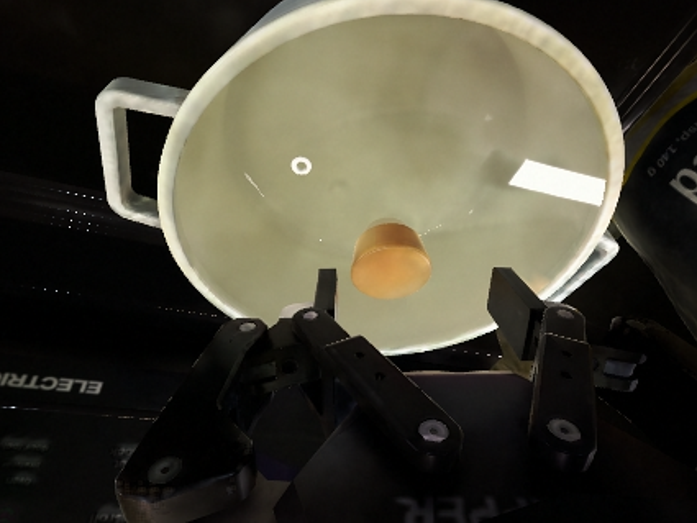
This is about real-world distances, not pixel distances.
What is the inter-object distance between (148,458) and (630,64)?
35.5 cm

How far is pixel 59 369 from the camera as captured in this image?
25.2cm

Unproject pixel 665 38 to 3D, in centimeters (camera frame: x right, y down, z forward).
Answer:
(21.6, -15.2, 25.5)

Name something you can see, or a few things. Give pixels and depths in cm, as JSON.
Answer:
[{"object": "white pot", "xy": [113, 102], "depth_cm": 17.1}]

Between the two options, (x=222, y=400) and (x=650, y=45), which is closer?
(x=222, y=400)

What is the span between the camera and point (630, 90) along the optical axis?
0.279m

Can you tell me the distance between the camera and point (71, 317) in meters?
0.321

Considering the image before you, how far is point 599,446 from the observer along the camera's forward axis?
0.252 ft

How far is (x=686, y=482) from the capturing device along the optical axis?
7.0 cm

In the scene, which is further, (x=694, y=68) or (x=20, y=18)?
(x=694, y=68)

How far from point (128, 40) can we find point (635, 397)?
12.89 inches

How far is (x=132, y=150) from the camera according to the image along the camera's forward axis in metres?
0.310

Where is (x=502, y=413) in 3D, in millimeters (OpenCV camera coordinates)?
(35, 34, 85)

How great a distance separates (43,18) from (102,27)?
34 millimetres

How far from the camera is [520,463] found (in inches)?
2.88

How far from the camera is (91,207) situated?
1.123 feet

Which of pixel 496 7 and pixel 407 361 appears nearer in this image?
pixel 496 7

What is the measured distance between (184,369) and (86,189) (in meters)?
0.189
